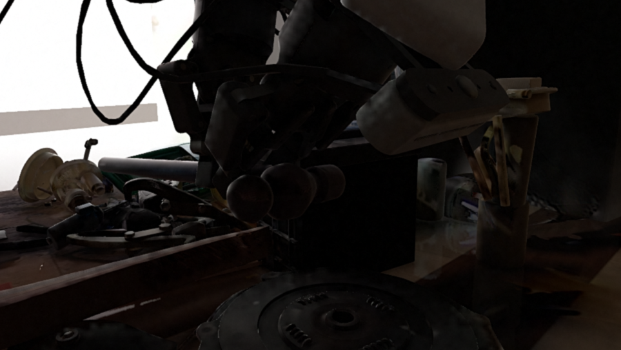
**I'd like the distance from the camera to point (30, 203).**
approx. 87.9cm

**Please tell me the depth of the brown wooden block @ (22, 315) as seen from the camera.**
approx. 37.2cm

**Which sits in front relative to the camera, point (188, 92) or the tall brownish cylinder @ (518, 119)?**
point (188, 92)

**How much distance separates the camera from the ball peen hammer @ (279, 200)?**
approx. 31.1cm

